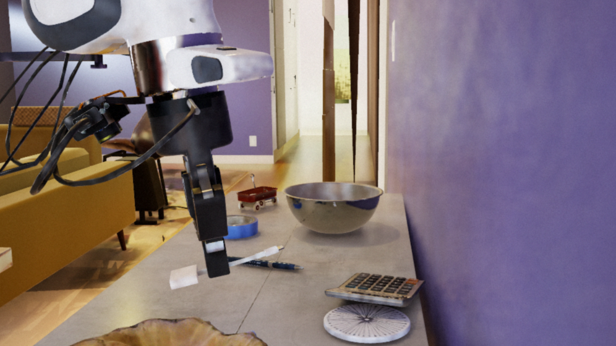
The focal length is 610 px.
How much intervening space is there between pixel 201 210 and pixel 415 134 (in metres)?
0.69

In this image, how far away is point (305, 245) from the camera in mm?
1085

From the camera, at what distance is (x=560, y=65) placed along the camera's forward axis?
1.037 ft

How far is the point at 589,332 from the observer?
0.28 metres

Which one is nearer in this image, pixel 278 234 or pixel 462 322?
pixel 462 322

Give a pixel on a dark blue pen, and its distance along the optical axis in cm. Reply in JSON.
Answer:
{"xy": [276, 263], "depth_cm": 95.1}

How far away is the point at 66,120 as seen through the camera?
47.8 cm

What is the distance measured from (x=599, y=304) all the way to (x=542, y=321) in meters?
0.09

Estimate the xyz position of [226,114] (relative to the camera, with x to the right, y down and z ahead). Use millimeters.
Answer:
(-77, -55, 572)

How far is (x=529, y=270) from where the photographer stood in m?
0.37

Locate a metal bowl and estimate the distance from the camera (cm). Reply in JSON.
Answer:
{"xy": [313, 204], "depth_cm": 111.0}

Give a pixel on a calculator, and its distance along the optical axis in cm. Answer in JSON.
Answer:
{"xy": [400, 294], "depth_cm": 79.4}

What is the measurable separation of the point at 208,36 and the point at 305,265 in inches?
20.17

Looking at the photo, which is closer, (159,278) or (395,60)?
(159,278)

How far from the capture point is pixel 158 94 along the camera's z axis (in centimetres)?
54.9

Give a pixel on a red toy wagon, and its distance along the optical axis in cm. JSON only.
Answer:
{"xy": [259, 191], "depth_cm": 142.1}

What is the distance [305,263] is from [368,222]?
29.9 cm

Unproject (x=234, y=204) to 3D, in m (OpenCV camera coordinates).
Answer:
(-0.172, 0.075, 1.432)

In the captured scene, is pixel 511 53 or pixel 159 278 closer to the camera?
pixel 511 53

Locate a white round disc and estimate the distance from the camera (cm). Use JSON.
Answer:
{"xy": [370, 324], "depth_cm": 72.0}

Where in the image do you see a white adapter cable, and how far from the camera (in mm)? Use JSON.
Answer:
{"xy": [187, 278], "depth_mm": 581}

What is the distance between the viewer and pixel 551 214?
12.98 inches

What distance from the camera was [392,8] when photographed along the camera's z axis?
6.735ft
